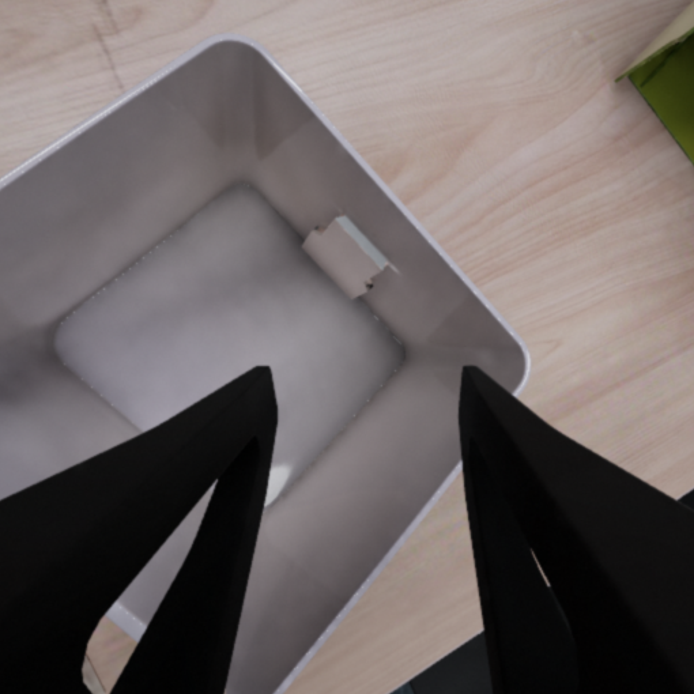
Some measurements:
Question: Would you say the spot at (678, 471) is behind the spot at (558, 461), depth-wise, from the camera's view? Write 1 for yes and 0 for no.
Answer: 1

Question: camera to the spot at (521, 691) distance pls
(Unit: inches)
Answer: 2.7 inches

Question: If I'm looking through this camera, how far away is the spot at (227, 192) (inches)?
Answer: 9.1 inches

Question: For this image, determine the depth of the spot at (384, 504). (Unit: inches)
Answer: 6.2 inches

